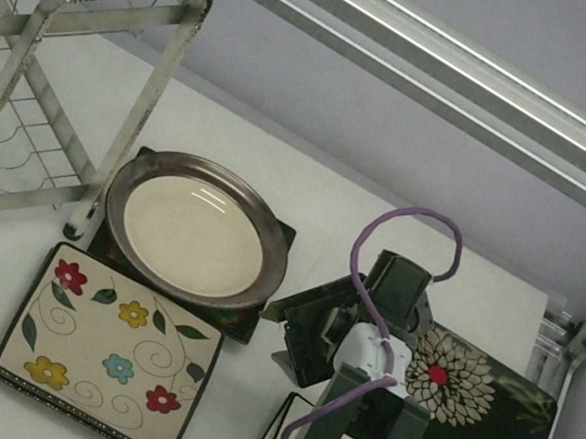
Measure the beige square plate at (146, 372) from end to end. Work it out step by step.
Physical size: about 21.6 cm
Opposite edges: (23, 300), (200, 398)
Size in the image = sqrt((200 - 23)^2 + (398 - 300)^2) = 202 px
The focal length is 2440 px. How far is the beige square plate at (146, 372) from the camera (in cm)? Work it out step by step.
Distance = focal length * physical size / size in the image = 2440 * 21.6 / 202 = 260.9 cm
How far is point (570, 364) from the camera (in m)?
3.045
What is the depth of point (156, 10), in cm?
246.1
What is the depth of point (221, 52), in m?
2.966
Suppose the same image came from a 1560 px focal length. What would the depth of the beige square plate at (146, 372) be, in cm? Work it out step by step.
Distance = focal length * physical size / size in the image = 1560 * 21.6 / 202 = 166.8 cm
